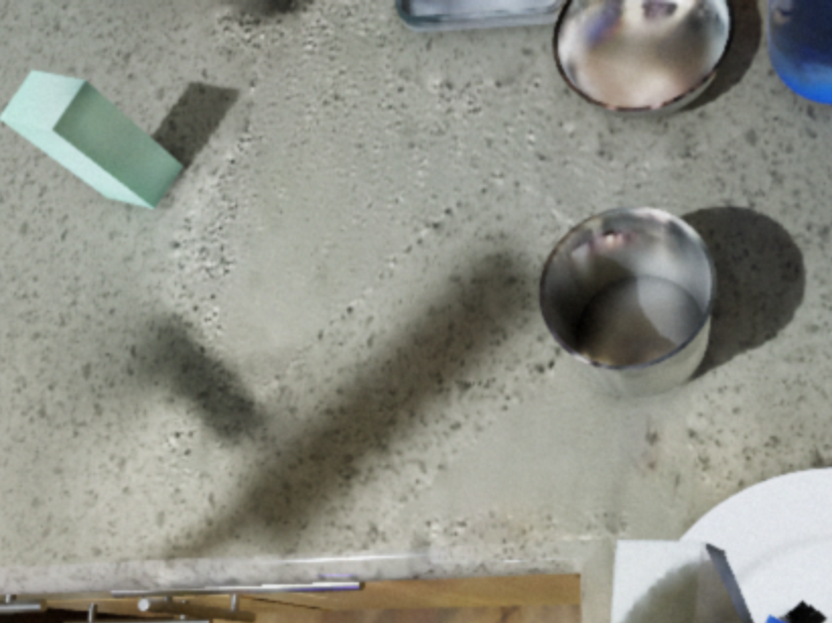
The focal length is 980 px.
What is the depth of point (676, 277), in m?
0.587
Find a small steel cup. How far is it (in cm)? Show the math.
Position in the image: (611, 268)
Edge pixels: (569, 231), (699, 362)
Apparent span = sqrt((699 - 569)^2 + (362 - 231)^2) = 185 px
True span ≈ 10.4 cm
Distance from the camera = focal length * true span / apparent span = 980 * 10.4 / 185 = 55.1 cm
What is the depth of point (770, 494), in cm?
53.2
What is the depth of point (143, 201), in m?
0.712
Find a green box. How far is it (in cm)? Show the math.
Position in the image: (59, 112)
Edge pixels: (22, 84), (166, 190)
Apparent span = sqrt((166 - 22)^2 + (190 - 84)^2) = 179 px
True span ≈ 12.1 cm
Distance from the camera = focal length * true span / apparent span = 980 * 12.1 / 179 = 66.2 cm
